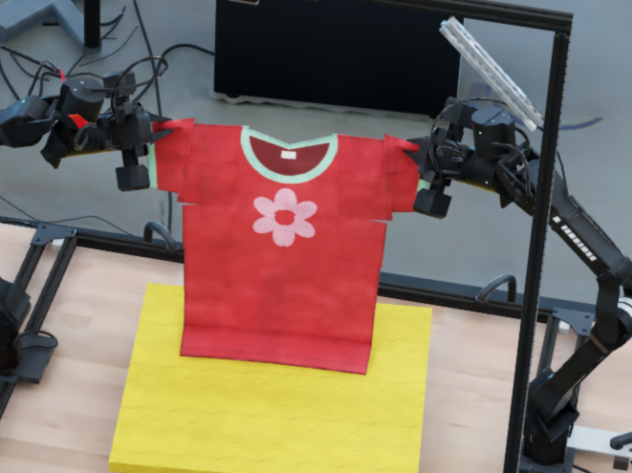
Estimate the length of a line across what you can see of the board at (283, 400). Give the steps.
Actual size ≈ 48.5 cm
Edge pixels: (124, 387), (423, 413)
Apparent size = √((423 − 124)² + (413 − 387)²) = 300 px
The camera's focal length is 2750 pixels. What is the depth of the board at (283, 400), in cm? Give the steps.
Distance from the camera = focal length × actual size ÷ apparent size = 2750 × 48.5 ÷ 300 = 444.6 cm
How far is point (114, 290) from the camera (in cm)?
476.7
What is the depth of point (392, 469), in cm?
432.3
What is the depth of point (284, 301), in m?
4.523
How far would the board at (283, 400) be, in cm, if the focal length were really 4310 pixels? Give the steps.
Distance from the camera = focal length × actual size ÷ apparent size = 4310 × 48.5 ÷ 300 = 696.8 cm
